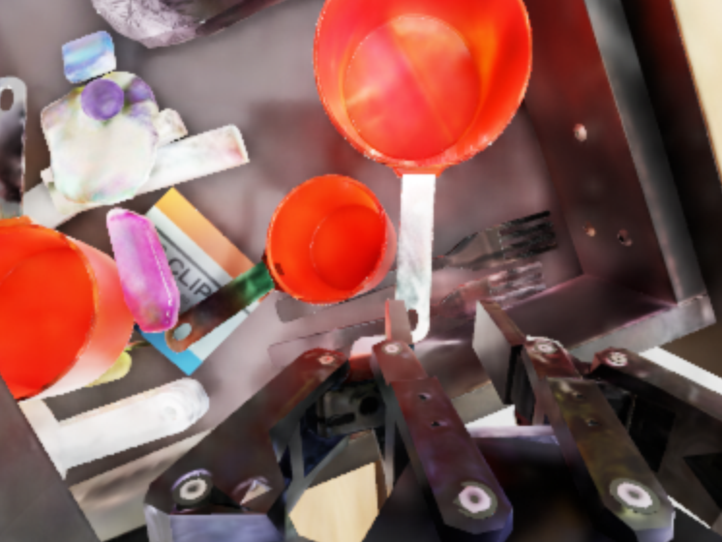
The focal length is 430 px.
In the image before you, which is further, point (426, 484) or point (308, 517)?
point (308, 517)

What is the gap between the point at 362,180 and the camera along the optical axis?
9.16 inches

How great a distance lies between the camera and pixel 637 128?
6.30 inches

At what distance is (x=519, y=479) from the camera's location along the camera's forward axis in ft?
0.27

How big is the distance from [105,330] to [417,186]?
14.5cm

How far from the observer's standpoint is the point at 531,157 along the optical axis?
232 mm

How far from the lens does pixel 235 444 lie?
8.6 cm

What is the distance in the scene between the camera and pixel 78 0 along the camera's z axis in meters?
0.22

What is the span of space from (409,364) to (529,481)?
1.62 inches

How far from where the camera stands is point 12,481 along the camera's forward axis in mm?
134

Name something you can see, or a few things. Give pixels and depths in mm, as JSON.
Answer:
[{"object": "red measuring cup", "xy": [335, 215], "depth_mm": 231}, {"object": "orange-red measuring cup", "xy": [33, 283], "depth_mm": 215}]

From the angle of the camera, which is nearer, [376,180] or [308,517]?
[376,180]

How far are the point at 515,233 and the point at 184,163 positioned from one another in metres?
0.17

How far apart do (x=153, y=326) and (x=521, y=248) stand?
0.631 ft

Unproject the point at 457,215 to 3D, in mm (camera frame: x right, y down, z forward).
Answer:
(54, -31, 237)

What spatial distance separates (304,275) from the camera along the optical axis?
0.718ft

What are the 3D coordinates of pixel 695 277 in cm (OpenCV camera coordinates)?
(13.5, 0.3, 17.0)

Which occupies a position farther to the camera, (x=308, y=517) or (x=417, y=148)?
(x=308, y=517)
